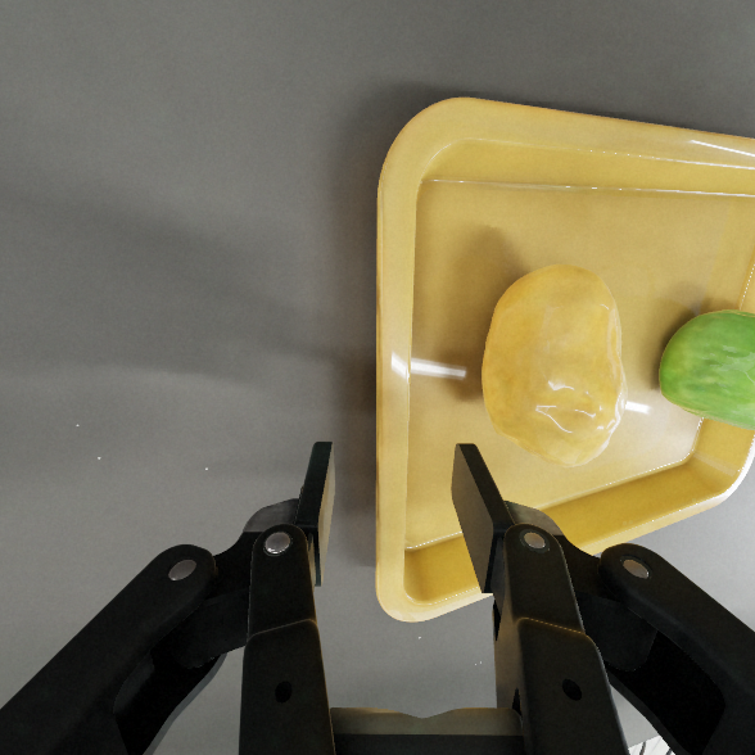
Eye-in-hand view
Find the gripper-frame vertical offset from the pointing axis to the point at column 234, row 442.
Down 20 millimeters.
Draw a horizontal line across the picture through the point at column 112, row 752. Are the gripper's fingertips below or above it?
Above.
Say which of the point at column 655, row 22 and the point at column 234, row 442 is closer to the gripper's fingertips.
The point at column 234, row 442.
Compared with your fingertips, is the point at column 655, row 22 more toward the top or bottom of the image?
Top.
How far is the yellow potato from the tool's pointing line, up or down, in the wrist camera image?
Up 29 millimeters.
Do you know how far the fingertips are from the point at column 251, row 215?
~111 millimeters.
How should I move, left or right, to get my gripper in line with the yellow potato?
Right.
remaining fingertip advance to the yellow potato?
~26 millimeters.
